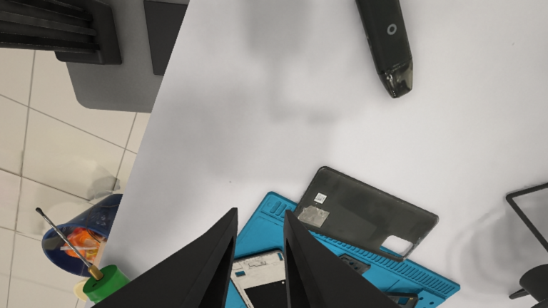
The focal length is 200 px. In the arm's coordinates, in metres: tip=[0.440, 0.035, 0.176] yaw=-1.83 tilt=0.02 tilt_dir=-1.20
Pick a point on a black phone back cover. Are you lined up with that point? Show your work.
Black phone back cover: pixel (363, 211)
Going straight down, the gripper lands at: (263, 157)
Error right in the image: about 0.107 m
Error up in the image: about -0.056 m
Image right, in the arm's axes = (cos(yaw), sin(yaw)) = (cos(-1.83), sin(-1.83)) = (-0.256, -0.967)
Image up, in the arm's axes = (-sin(yaw), cos(yaw)) = (0.967, -0.256)
Move = error right * image right + error up * image up = 0.107 * (-0.256, -0.967) + (-0.056) * (0.967, -0.256) = (-0.082, -0.089) m
New position = tip + move = (0.440, 0.035) + (-0.082, -0.089) = (0.358, -0.054) m
Length of the move = sqrt((-0.082)^2 + (-0.089)^2) = 0.121 m
Lined up (within 0.02 m)? 0.121 >= 0.02, so no
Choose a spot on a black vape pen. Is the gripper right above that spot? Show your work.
Black vape pen: pixel (394, 45)
Going straight down, the gripper lands at: (263, 157)
Error right in the image: about 0.089 m
Error up in the image: about 0.095 m
Image right, in the arm's axes = (cos(yaw), sin(yaw)) = (cos(-1.83), sin(-1.83)) = (-0.256, -0.967)
Image up, in the arm's axes = (-sin(yaw), cos(yaw)) = (0.967, -0.256)
Move = error right * image right + error up * image up = 0.089 * (-0.256, -0.967) + 0.095 * (0.967, -0.256) = (0.069, -0.110) m
New position = tip + move = (0.440, 0.035) + (0.069, -0.110) = (0.509, -0.075) m
Length of the move = sqrt(0.069^2 + (-0.110)^2) = 0.130 m
Lined up (within 0.02 m)? 0.130 >= 0.02, so no
